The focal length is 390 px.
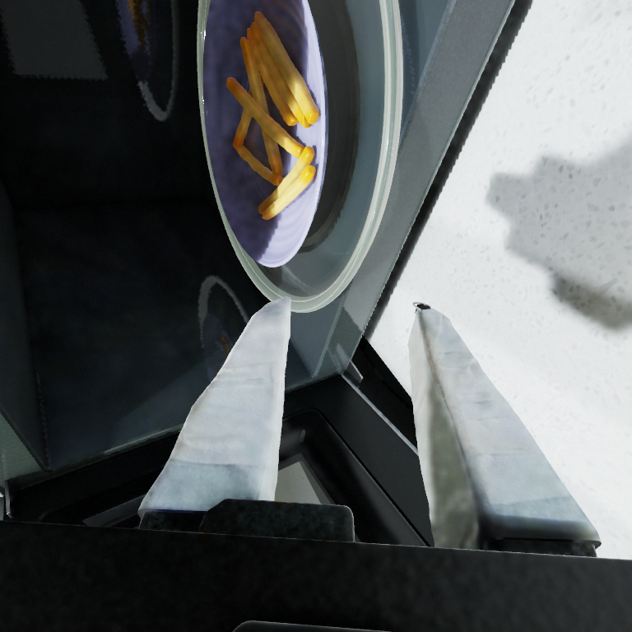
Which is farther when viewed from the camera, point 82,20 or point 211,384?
point 82,20

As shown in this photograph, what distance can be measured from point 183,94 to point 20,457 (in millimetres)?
363

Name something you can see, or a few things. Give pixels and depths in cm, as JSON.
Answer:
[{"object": "yellow french fry", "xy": [310, 110], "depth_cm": 22.4}]

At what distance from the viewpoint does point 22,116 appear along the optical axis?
14.10 inches

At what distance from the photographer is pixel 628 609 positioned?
0.04m

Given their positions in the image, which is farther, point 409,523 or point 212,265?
point 212,265

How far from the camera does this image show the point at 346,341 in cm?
32.8

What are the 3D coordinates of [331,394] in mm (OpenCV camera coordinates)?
(13, 68, 338)

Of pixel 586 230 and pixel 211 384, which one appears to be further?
pixel 586 230

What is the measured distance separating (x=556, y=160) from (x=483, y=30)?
69mm

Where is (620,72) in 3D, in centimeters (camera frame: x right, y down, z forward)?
(12.7, -10.1, 16.4)

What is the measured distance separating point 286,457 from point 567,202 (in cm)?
23.6

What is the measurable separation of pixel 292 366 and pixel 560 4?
0.936 ft

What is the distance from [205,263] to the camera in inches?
16.42

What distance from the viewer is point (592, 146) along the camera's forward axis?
0.18 m

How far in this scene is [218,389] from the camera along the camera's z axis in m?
0.08

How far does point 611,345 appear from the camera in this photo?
0.625 ft

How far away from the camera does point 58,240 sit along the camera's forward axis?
15.55 inches
